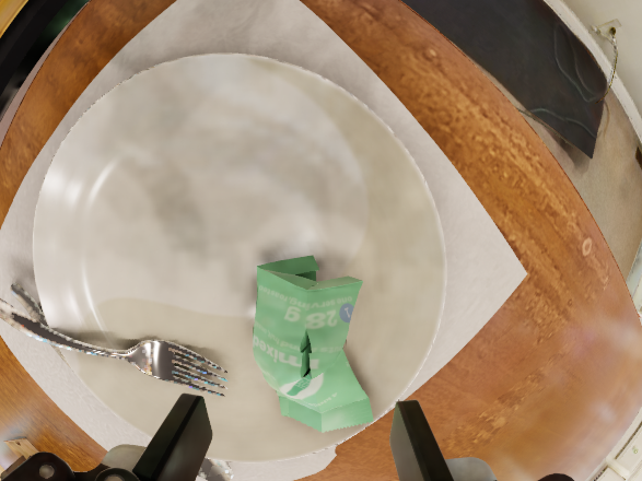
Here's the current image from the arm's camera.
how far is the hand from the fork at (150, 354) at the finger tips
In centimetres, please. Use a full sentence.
From the fingertips, the distance to the fork at (150, 354) comes to 10.3 cm.
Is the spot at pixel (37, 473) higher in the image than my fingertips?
No.
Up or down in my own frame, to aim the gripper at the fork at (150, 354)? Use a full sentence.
For pointing at the fork at (150, 354), the required vertical shift in the end effector's frame is down.
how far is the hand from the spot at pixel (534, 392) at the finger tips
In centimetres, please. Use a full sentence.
From the fingertips, the distance to the spot at pixel (534, 392) comes to 24.6 cm.
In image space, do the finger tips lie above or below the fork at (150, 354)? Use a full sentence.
In the image, the finger tips are below the fork at (150, 354).
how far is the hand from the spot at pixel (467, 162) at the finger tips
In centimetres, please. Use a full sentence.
From the fingertips, the distance to the spot at pixel (467, 162) comes to 15.5 cm.
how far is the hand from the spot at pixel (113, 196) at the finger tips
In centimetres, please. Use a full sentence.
From the fingertips, the distance to the spot at pixel (113, 196) comes to 13.4 cm.
